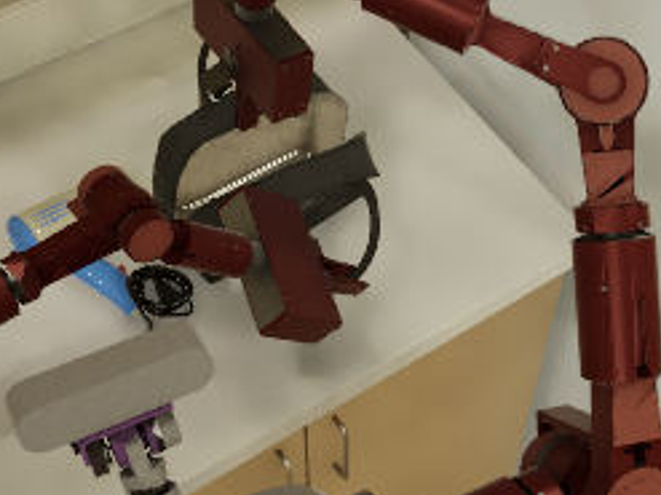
(1) What's the distance from my viewpoint to the point at x=333, y=317? A rough figure will do.
Solution: Roughly 1.4 meters
(2) Check whether the distance from the camera to the point at x=338, y=279 exceeds 3 meters.
Solution: No
(3) Tell me if the point at x=175, y=338 is farther away than the black coiled cord located at x=137, y=284.
Solution: No
(4) Find the distance between the point at x=121, y=400 and the black coiled cord located at x=137, y=284. A rough figure will do.
Solution: Roughly 0.5 meters
(5) I'd like to know which is nearer the camera: the point at x=499, y=359 or the point at x=635, y=397.
Solution: The point at x=635, y=397
(6) Say how far the point at x=156, y=397 is from the point at x=338, y=279. A rough figure will do.
Solution: Roughly 0.4 meters
(7) What is the true 3D distance from the point at x=499, y=359 to the point at x=175, y=338? A rough figure will do.
Solution: Roughly 0.8 meters
(8) what is distance between the point at x=635, y=397 and the point at x=333, y=317
A rough figure will do.
Solution: Roughly 0.4 meters
